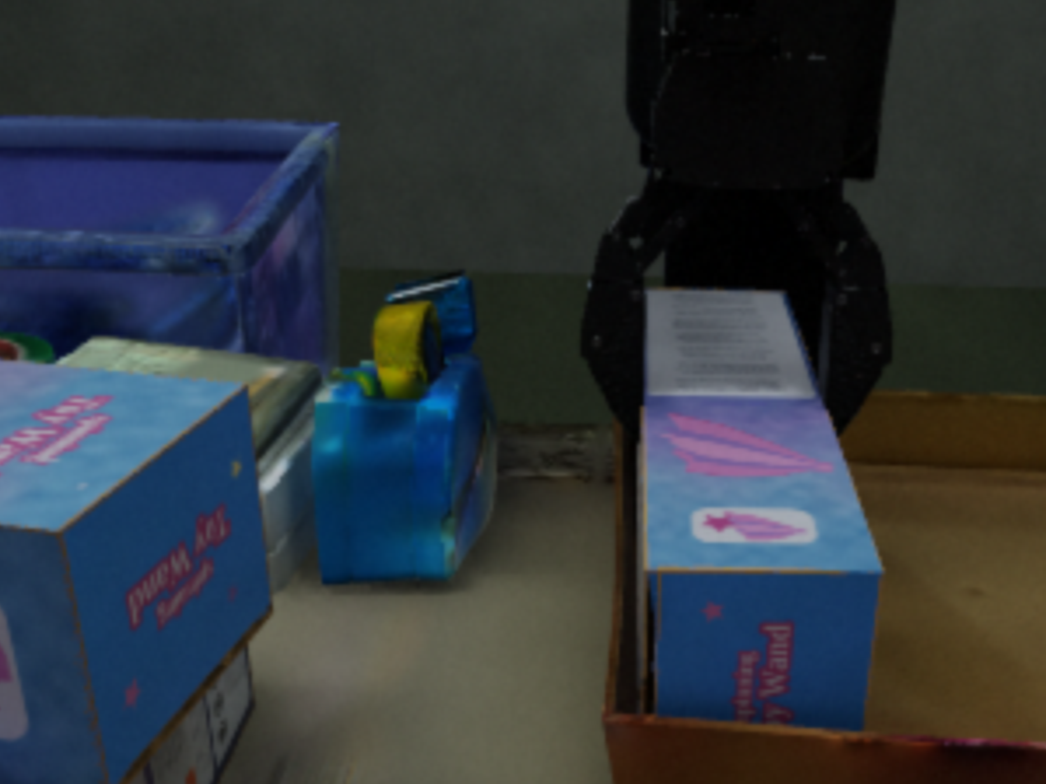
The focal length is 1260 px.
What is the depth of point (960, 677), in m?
0.579
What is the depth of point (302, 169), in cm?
102.0
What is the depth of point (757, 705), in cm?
47.2
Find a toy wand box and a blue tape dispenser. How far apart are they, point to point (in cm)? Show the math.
Toy wand box: at (736, 645), depth ≈ 46.0 cm
Blue tape dispenser: at (421, 390), depth ≈ 63.2 cm
Offset across the image ≈ 18.2 cm
Depth offset = 63.2 - 46.0 = 17.2 cm
Straight-line distance = √(offset across the image² + depth offset²) = √(18.2² + 17.2²) = 25.0 cm
